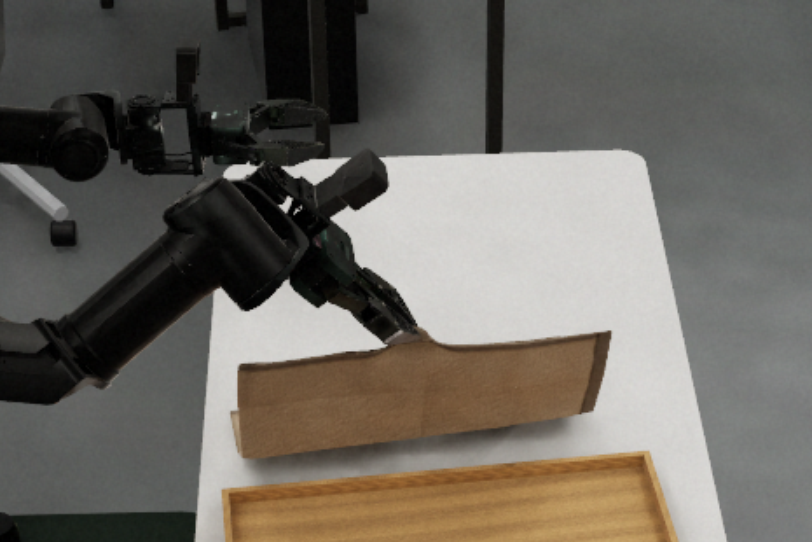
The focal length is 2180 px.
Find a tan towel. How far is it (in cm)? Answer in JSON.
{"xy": [407, 392], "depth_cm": 247.0}
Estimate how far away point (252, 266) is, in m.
2.13
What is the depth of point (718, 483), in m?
3.84
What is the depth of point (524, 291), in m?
2.86
